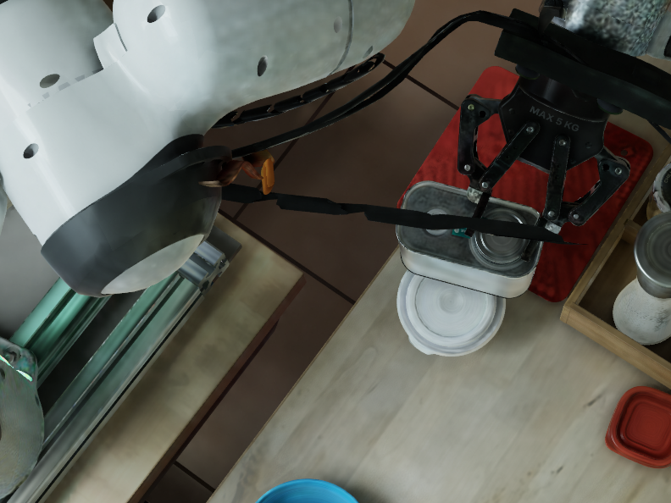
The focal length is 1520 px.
When the surface at (573,146) and the small red lid at (635,434) are compared by camera distance, the farther is the small red lid at (635,434).
When the surface at (665,339) and the surface at (530,124) are compared by distance to the camera, the closer is the surface at (530,124).
By my estimate, the salt grinder at (638,310) is 131 cm from the camera.
